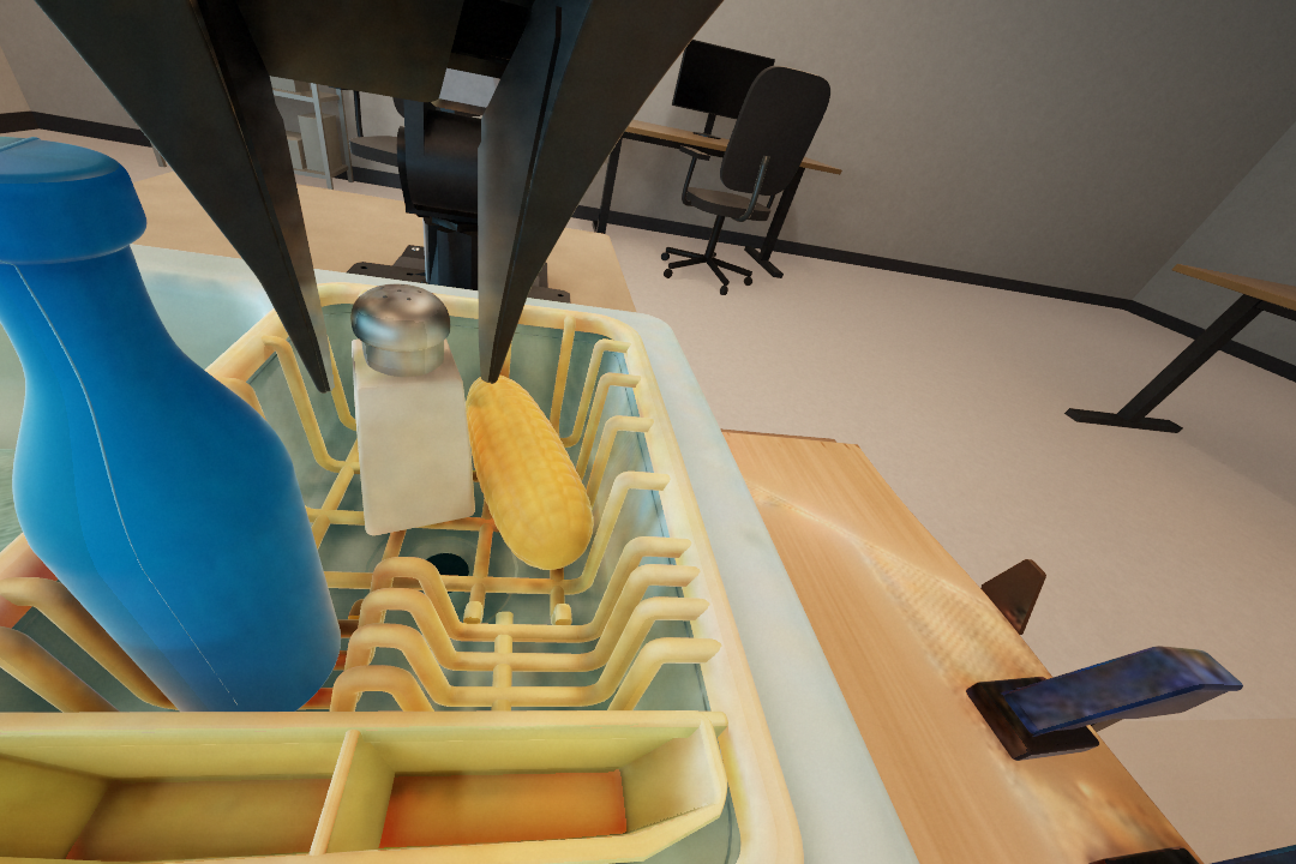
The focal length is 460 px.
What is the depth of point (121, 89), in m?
0.07
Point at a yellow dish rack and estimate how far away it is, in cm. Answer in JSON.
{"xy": [407, 801], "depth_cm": 9.2}
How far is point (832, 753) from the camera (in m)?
0.08
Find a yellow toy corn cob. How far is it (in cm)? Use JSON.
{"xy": [545, 529], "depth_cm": 13.4}
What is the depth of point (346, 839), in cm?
6.4
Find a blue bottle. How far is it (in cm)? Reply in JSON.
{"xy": [198, 605], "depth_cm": 6.9}
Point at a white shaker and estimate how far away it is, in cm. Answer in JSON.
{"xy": [390, 418], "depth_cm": 13.0}
